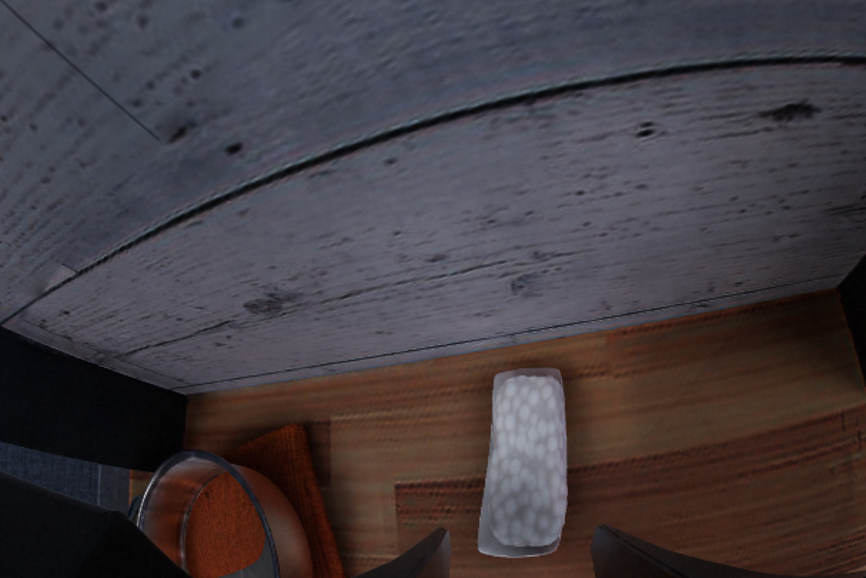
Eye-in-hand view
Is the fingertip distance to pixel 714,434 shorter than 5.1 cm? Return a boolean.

false

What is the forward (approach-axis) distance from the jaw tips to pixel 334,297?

about 4.2 cm

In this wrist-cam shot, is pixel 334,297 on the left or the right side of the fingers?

left

